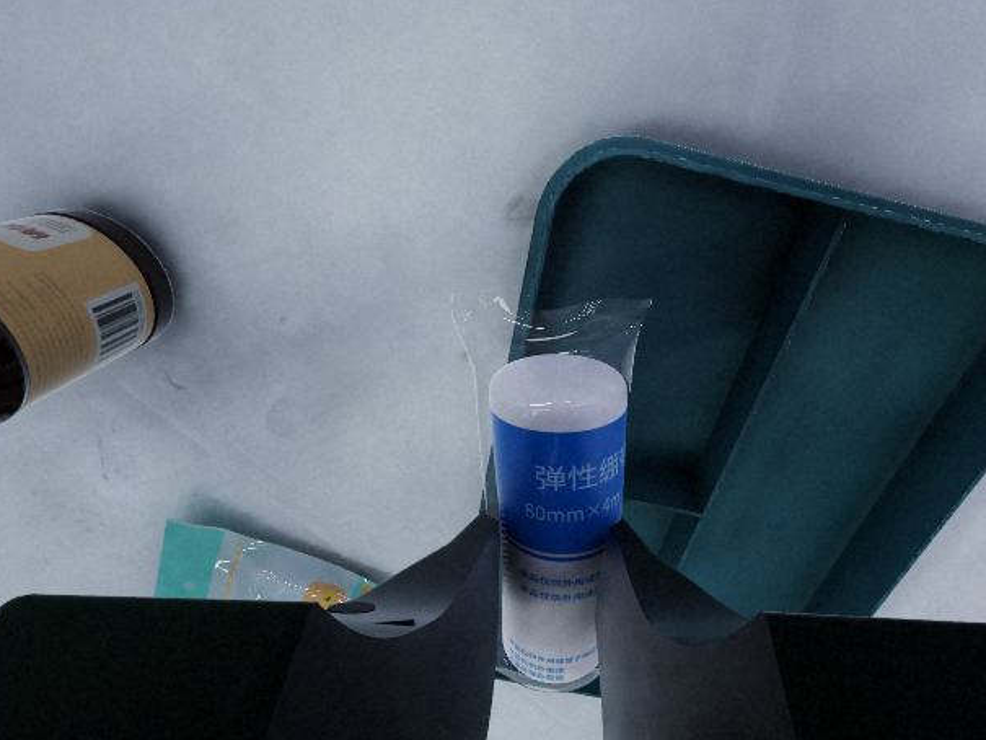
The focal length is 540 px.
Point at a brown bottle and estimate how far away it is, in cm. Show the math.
Location: (85, 290)
Opposite edges: (20, 218), (58, 390)
Apparent span = √((58 − 20)² + (390 − 218)²) = 176 px
Real span ≈ 4.9 cm
Depth = focal length × real span / apparent span = 540 × 4.9 / 176 = 15.0 cm
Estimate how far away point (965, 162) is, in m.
0.152
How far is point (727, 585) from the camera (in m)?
0.240
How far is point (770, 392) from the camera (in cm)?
19.0
